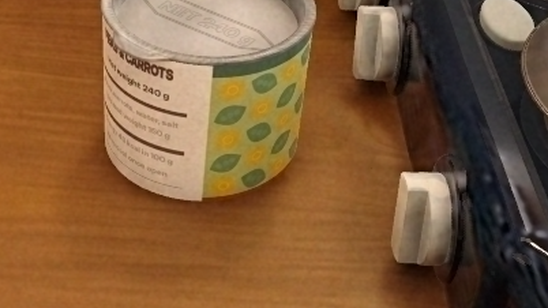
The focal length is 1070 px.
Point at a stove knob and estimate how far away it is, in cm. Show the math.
Pixel: (413, 211)
Endpoints: (418, 264), (428, 173)
Size in the image = sqrt((428 - 418)^2 + (264 - 173)^2) = 92 px
Actual size ≈ 2.7 cm
Distance = focal length * actual size / size in the image = 1070 * 2.7 / 92 = 31.4 cm
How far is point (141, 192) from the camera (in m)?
0.347
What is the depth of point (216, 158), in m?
0.333
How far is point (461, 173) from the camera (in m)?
0.303
